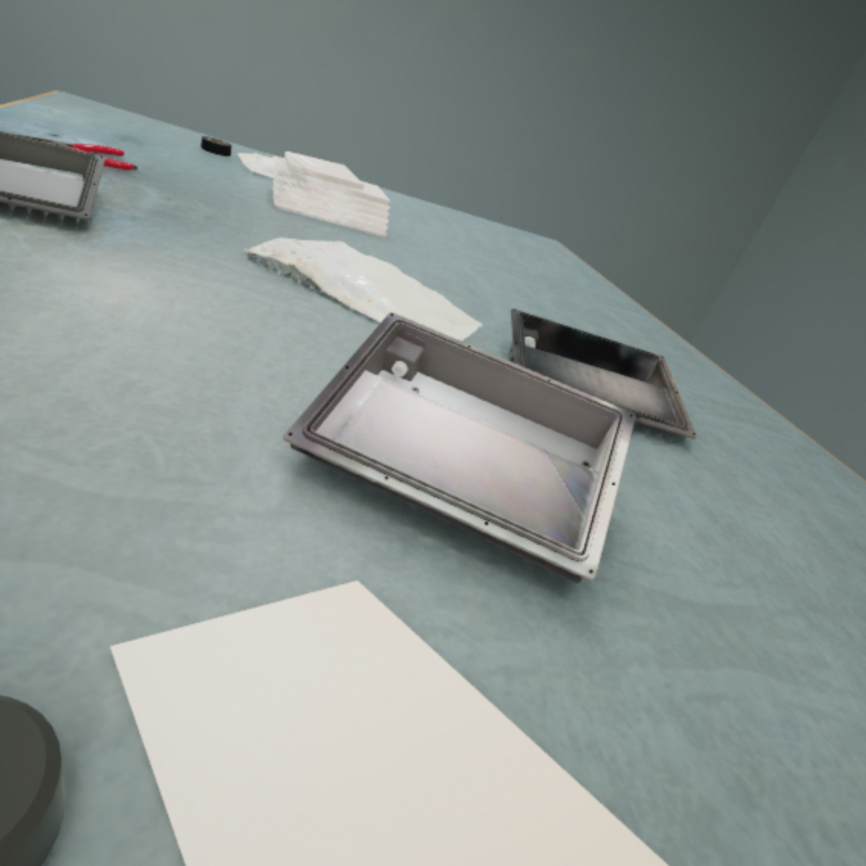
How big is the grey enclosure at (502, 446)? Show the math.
Physical span ≈ 21.7 cm
Opposite edges: (338, 372), (614, 498)
Span in pixels = √((614 − 338)² + (498 − 372)²) = 303 px
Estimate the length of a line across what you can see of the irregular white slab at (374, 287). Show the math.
Physical span ≈ 28.3 cm
Opposite edges: (272, 240), (471, 333)
Span in pixels = √((471 − 272)² + (333 − 240)²) = 220 px
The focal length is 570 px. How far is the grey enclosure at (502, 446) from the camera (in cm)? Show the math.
Distance = focal length × physical span / span in pixels = 570 × 21.7 / 303 = 40.8 cm
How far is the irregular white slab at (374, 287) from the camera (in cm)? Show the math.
Distance = focal length × physical span / span in pixels = 570 × 28.3 / 220 = 73.3 cm
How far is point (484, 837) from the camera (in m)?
0.24
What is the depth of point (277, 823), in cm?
22.3
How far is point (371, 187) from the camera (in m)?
1.09
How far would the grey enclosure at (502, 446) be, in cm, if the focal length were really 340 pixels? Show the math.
Distance = focal length × physical span / span in pixels = 340 × 21.7 / 303 = 24.3 cm
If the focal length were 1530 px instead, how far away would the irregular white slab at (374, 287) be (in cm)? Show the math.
Distance = focal length × physical span / span in pixels = 1530 × 28.3 / 220 = 196.8 cm
